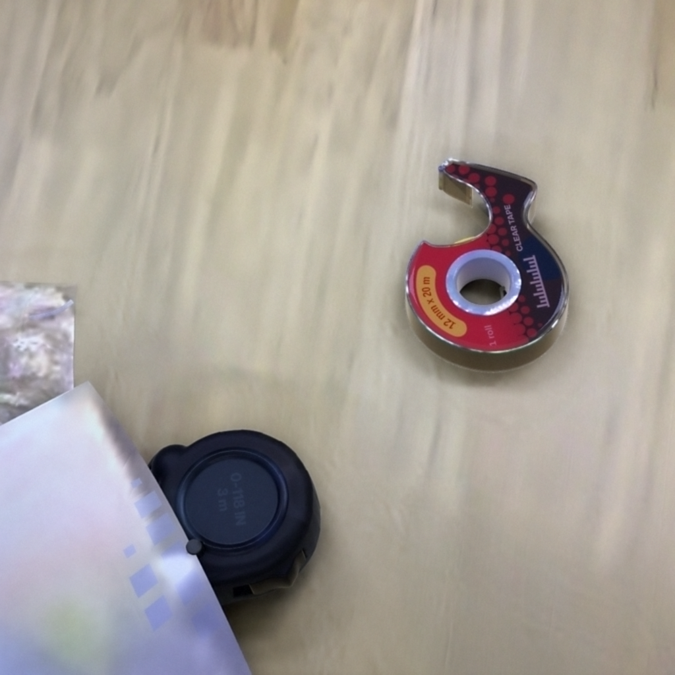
If you stretched a string from the spot at pixel (313, 354) straight to the tape dispenser at (531, 331), how long would it be, in metres? Number only.
0.087
Estimate the camera's range to the spot at pixel (330, 31). Give it in metres. Number only.
0.961
From where this photo was taken, how far away is the tape dispenser at (531, 331), in metres? Number only.
0.871
Say the depth of the spot at pixel (313, 354). Give it in metres. Number only.
0.888
Depth of the spot at pixel (397, 553) from the viewer, in metres? Number only.
0.847
Tell me the distance from the viewpoint to the spot at pixel (338, 285). Give it in metres. Number only.
0.902
Tell me the distance from the viewpoint to the spot at pixel (367, 643). Give it in metres. Number only.
0.830
Compute the depth of the spot at pixel (333, 559) in camera coordinates. Give it in metres. Number only.
0.847
